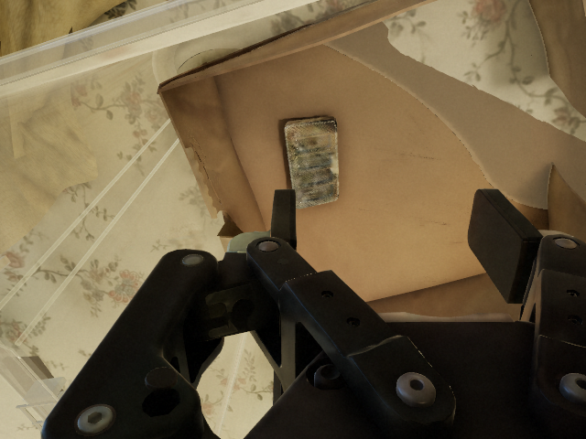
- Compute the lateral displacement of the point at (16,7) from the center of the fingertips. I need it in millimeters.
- Left: 198 millimeters
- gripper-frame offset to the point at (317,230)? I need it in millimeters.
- Left: 5 millimeters / down: 141 millimeters / forward: 254 millimeters
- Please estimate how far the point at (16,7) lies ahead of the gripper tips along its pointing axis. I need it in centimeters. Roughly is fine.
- 17 centimeters
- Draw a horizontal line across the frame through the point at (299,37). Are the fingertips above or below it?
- Below
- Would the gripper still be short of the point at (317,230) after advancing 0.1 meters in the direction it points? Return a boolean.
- True
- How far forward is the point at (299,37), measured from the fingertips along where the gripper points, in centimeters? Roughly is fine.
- 21 centimeters
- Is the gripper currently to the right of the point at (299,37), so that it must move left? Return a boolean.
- True
